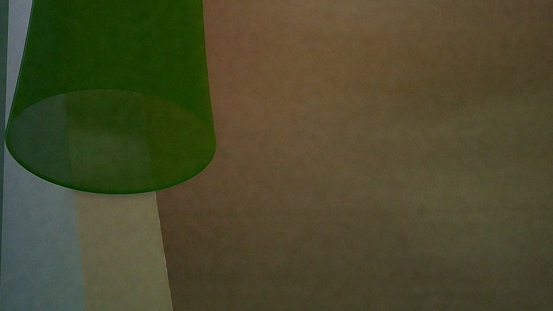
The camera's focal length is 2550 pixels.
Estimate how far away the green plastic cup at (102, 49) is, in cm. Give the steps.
True span ≈ 6.4 cm
Endpoints: (23, 49), (205, 49)
Span in pixels = 205 - 23 = 182 px
Depth = focal length × true span / span in pixels = 2550 × 6.4 / 182 = 89.7 cm
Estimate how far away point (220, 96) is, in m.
1.09
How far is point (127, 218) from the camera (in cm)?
88.3
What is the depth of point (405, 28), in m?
1.16
